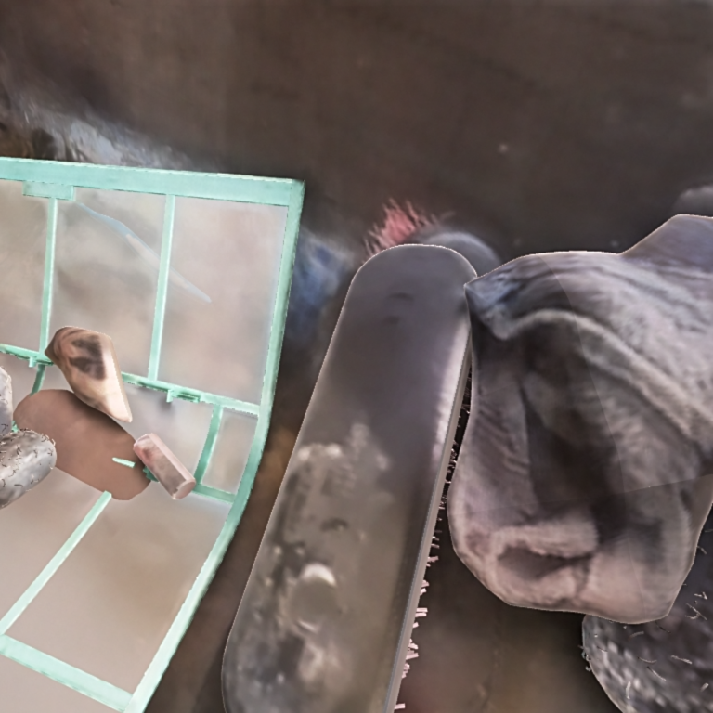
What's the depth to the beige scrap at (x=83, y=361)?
Roughly 21.4 cm from the viewpoint.
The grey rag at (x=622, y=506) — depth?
Roughly 10.6 cm from the viewpoint.
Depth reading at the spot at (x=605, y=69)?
12.8 cm from the camera.
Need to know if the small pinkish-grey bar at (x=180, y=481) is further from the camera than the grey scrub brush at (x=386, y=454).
yes
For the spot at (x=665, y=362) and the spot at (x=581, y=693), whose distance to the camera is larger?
Farther: the spot at (x=581, y=693)
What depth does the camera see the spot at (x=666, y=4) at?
Close to 11.6 cm.
